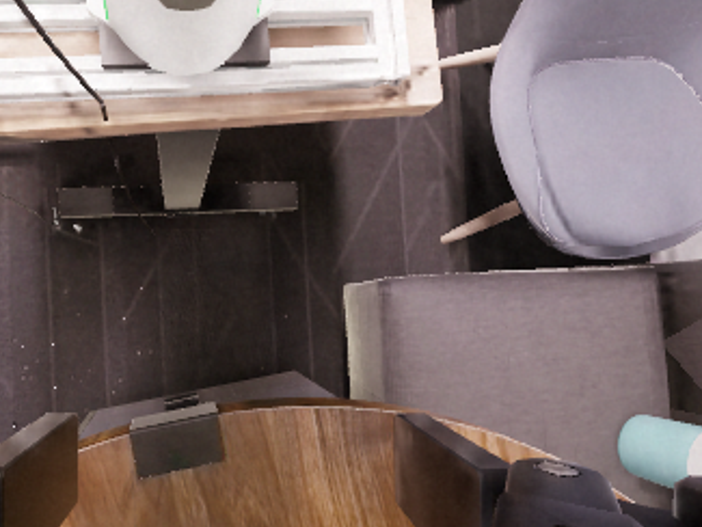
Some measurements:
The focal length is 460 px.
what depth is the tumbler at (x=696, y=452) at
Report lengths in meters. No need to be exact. 1.1 metres
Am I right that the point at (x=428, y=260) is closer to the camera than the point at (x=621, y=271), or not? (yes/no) no
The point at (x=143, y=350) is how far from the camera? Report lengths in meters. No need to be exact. 1.2 metres
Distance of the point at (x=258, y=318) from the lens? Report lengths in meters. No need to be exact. 1.3 metres
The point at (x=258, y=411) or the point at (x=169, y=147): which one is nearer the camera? the point at (x=258, y=411)
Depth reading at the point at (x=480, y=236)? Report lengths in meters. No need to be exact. 1.6 metres
